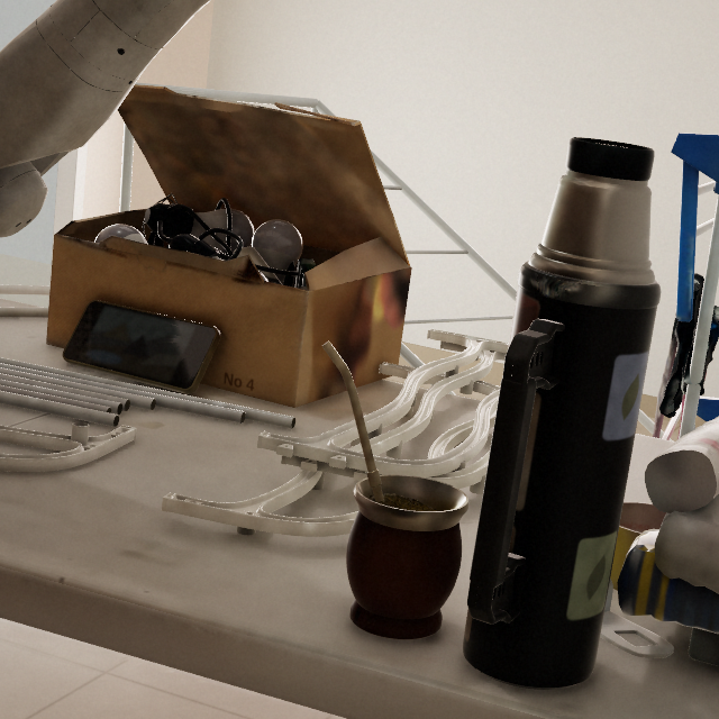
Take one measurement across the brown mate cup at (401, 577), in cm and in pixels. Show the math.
True size ≈ 11.7 cm
Edges: (394, 638), (414, 476)
Apparent size = √((414 - 394)² + (638 - 476)²) = 163 px
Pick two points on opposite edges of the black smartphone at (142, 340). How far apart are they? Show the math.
True size ≈ 7.9 cm
Edges: (132, 380), (150, 312)
Apparent size = √((150 - 132)² + (380 - 312)²) = 70 px
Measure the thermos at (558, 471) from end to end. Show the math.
True size ≈ 32.9 cm
Edges: (524, 687), (606, 177)
Apparent size = √((606 - 524)² + (687 - 177)²) = 517 px
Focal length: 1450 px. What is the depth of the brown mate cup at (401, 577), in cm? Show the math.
Depth = focal length × true size / apparent size = 1450 × 11.7 / 163 = 104.1 cm
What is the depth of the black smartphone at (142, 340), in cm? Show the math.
Depth = focal length × true size / apparent size = 1450 × 7.9 / 70 = 163.6 cm
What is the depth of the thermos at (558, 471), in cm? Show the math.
Depth = focal length × true size / apparent size = 1450 × 32.9 / 517 = 92.3 cm
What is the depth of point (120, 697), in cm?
234.1
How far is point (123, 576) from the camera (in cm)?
102.6
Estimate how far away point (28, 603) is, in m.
1.017
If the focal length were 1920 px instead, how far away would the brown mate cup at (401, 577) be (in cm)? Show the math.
Depth = focal length × true size / apparent size = 1920 × 11.7 / 163 = 137.8 cm
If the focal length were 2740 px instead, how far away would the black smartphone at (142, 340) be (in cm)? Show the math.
Depth = focal length × true size / apparent size = 2740 × 7.9 / 70 = 309.2 cm
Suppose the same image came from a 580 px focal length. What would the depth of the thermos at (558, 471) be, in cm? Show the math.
Depth = focal length × true size / apparent size = 580 × 32.9 / 517 = 36.9 cm
